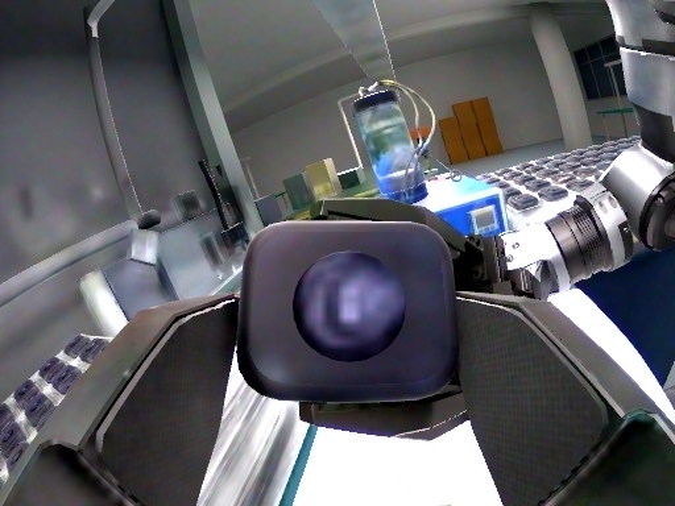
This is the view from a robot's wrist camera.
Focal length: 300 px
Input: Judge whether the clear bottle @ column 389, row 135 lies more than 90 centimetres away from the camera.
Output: No.
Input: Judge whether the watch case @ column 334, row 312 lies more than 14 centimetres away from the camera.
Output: No.
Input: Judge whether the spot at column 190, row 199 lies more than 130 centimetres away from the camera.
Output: No.
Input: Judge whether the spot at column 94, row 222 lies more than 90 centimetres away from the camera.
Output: No.
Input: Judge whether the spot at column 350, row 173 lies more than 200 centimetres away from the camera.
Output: No.
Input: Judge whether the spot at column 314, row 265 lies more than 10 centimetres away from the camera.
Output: No.
